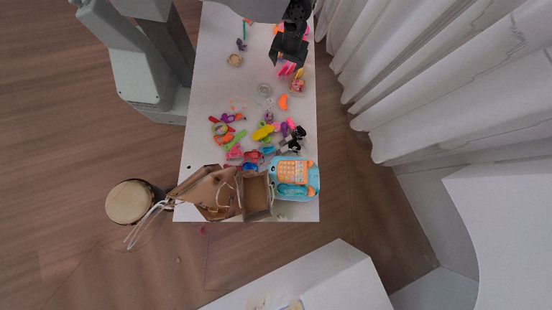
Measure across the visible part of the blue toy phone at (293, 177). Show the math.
Actual size ~ 14.1 cm
Edges: (291, 200), (295, 157)
Size in pixels = sqrt((295 - 291)**2 + (200 - 157)**2) = 43 px
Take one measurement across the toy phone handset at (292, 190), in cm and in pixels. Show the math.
Actual size ~ 8.9 cm
Edges: (277, 190), (306, 191)
Size in pixels = sqrt((306 - 277)**2 + (191 - 190)**2) = 29 px
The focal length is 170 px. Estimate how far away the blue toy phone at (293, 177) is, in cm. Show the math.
Distance from the camera = focal length * actual size / size in pixels = 170 * 14.1 / 43 = 55.7 cm
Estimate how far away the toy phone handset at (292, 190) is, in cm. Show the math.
Distance from the camera = focal length * actual size / size in pixels = 170 * 8.9 / 29 = 52.2 cm
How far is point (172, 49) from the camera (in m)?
0.753
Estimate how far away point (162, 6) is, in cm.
57.4
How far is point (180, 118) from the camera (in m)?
1.041
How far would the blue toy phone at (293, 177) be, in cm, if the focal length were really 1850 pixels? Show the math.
Distance from the camera = focal length * actual size / size in pixels = 1850 * 14.1 / 43 = 606.6 cm
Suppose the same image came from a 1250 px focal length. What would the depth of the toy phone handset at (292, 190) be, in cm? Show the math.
Distance from the camera = focal length * actual size / size in pixels = 1250 * 8.9 / 29 = 383.6 cm
